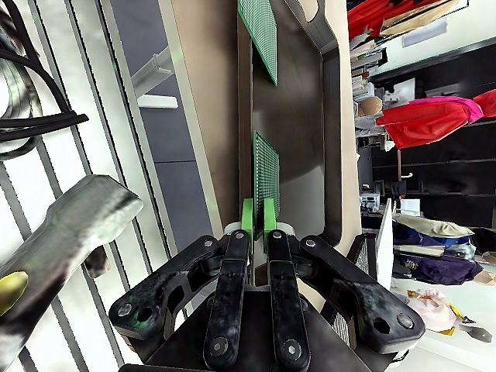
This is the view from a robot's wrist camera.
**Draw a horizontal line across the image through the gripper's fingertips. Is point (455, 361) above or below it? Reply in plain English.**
Point (455, 361) appears below the gripper's fingertips in the image.

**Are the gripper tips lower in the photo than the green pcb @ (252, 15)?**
Yes.

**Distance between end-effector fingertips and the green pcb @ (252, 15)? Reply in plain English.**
Distance from the fingertips to the green pcb @ (252, 15): 0.166 m.

